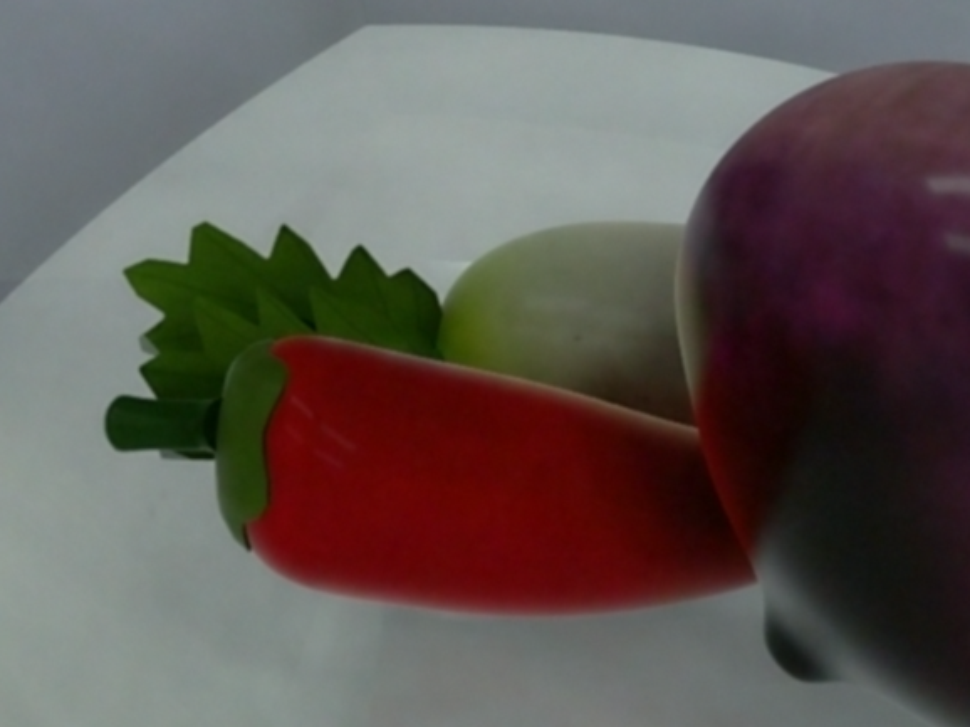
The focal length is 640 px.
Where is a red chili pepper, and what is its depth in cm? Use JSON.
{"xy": [603, 514], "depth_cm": 7.0}
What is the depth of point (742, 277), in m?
0.045
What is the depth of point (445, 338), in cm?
11.9
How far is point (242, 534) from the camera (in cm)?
6.6
